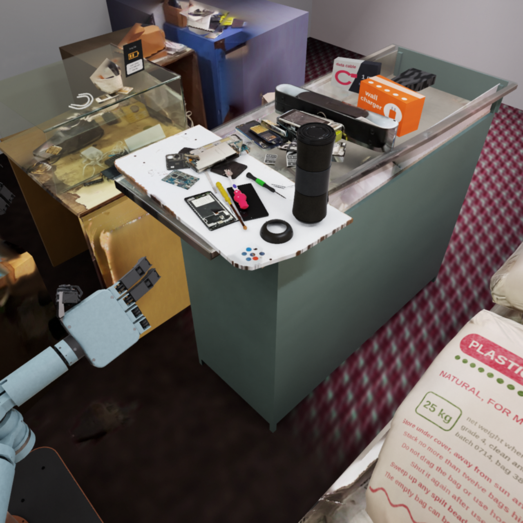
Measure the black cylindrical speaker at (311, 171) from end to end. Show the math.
Physical size ≈ 24.6 cm
Edges: (305, 224), (317, 122)
Size in the image = √((317 - 305)² + (224 - 122)²) = 103 px
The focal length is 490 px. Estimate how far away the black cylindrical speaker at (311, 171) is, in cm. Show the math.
Distance = focal length · physical size / size in the image = 490 · 24.6 / 103 = 117.0 cm
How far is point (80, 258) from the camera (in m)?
2.778
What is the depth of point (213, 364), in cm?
213.3
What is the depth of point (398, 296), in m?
2.314
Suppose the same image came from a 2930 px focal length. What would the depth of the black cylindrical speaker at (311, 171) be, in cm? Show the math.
Distance = focal length · physical size / size in the image = 2930 · 24.6 / 103 = 699.8 cm
